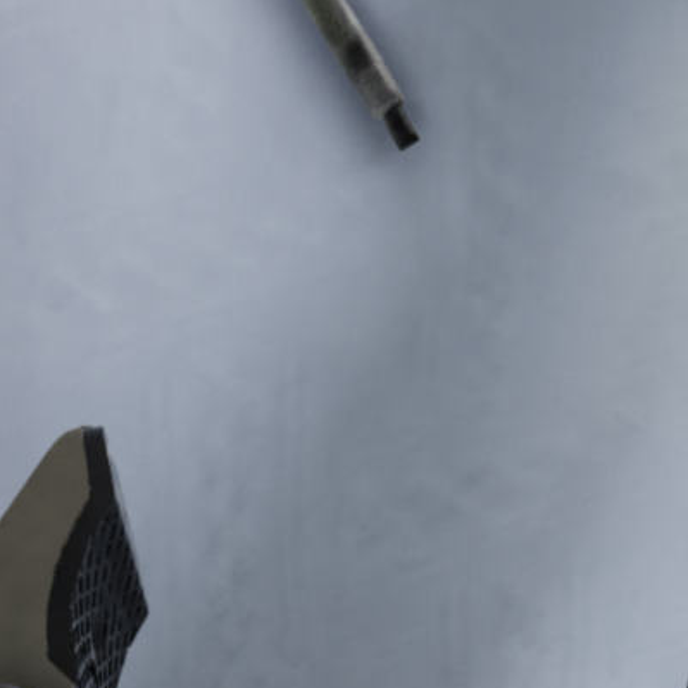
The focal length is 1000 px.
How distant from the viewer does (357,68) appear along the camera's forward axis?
0.24 m

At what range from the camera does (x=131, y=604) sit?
119 millimetres

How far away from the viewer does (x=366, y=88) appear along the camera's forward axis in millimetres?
245

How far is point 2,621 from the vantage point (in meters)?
0.10

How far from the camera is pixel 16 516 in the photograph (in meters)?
0.11

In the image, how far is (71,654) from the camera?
0.10 metres

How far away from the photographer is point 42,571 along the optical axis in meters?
0.10

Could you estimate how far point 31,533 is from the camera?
10.7 centimetres

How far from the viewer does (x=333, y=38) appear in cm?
24.5

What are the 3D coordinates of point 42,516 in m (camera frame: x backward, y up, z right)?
(-0.109, -0.018, -0.032)
